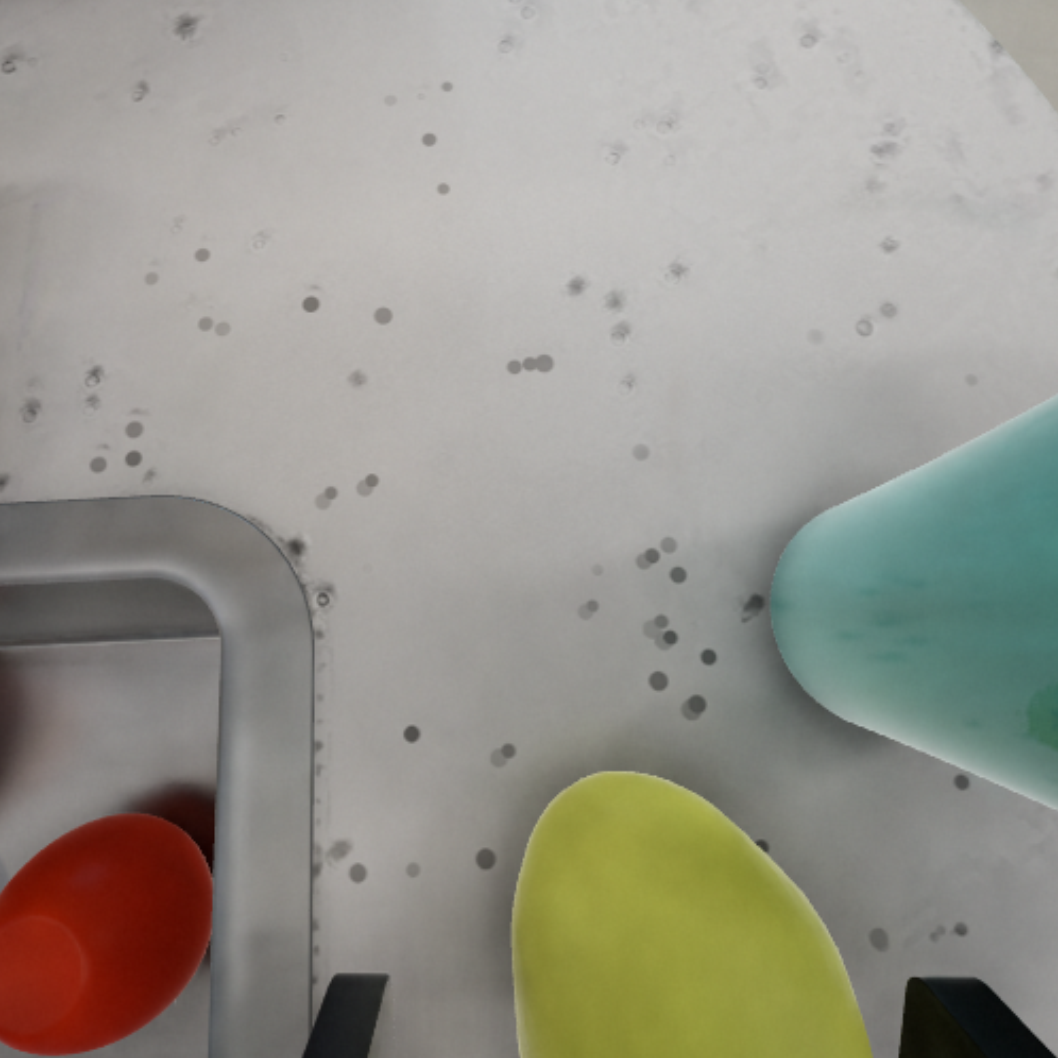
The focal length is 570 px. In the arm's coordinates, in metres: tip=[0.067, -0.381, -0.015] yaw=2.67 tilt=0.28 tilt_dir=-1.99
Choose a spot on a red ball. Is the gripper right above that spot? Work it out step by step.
Red ball: pixel (111, 935)
Spot straight below the gripper: (614, 942)
Offset right in the picture ~ -0.100 m
Offset up in the picture ~ -0.016 m
Picture right, in the arm's axes = (cos(yaw), sin(yaw)) = (cos(2.67), sin(2.67)) = (-0.891, 0.454)
Picture up, in the arm's axes = (-sin(yaw), cos(yaw)) = (-0.454, -0.891)
Move = offset right * picture right + offset up * picture up = -0.100 * (-0.891, 0.454) + (-0.016) * (-0.454, -0.891) = (0.096, -0.031) m
New position = tip + move = (0.067, -0.381) + (0.096, -0.031) = (0.163, -0.412) m
Length of the move = sqrt(0.096**2 + (-0.031)**2) = 0.101 m
Lined up (within 0.02 m)? 0.101 >= 0.02, so no
